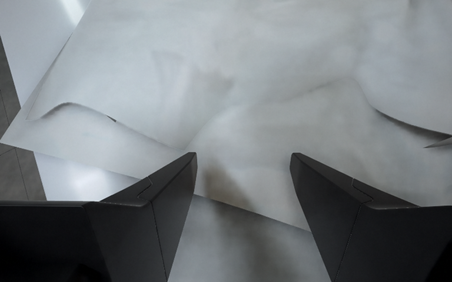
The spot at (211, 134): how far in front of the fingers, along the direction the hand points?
2.1 cm more.
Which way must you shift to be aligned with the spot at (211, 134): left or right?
Left.
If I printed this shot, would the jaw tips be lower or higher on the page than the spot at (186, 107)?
The jaw tips are lower in the shot.
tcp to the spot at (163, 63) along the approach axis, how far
That'd be 4.3 cm.
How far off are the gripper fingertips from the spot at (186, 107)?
It's 5.0 cm.
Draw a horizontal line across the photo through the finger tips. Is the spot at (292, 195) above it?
No.
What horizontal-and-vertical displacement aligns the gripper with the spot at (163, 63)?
5.1 cm left and 4.7 cm up.
